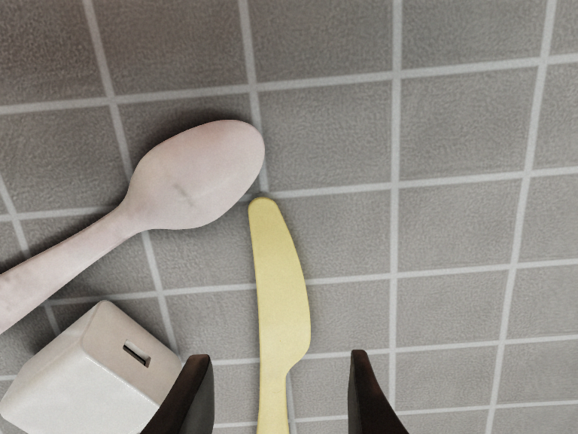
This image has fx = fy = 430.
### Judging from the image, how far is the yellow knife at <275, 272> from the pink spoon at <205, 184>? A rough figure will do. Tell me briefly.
Approximately 2 inches.

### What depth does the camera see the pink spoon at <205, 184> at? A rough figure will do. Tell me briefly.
Maybe 6 inches.

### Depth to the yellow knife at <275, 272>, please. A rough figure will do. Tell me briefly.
It's 7 inches away.

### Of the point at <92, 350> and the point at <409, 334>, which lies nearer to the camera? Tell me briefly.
The point at <92, 350> is in front.

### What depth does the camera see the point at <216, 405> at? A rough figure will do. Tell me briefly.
Around 8 inches.

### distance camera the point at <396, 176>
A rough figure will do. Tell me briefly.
It's 6 inches away.

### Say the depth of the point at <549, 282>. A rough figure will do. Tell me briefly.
7 inches.

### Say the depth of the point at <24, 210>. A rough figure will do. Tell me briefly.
Roughly 6 inches from the viewpoint.

